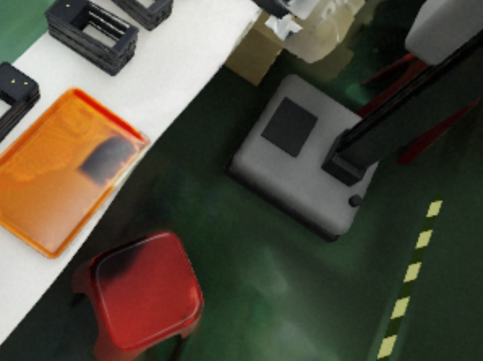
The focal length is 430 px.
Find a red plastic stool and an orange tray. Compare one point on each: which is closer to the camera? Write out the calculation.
Red plastic stool: at (138, 297), depth ≈ 100.5 cm
Orange tray: at (59, 144), depth ≈ 78.8 cm
Comparison: 78.8 < 100.5
Answer: orange tray
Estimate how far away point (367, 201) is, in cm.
174.2
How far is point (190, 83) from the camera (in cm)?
90.7
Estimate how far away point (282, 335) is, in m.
1.462
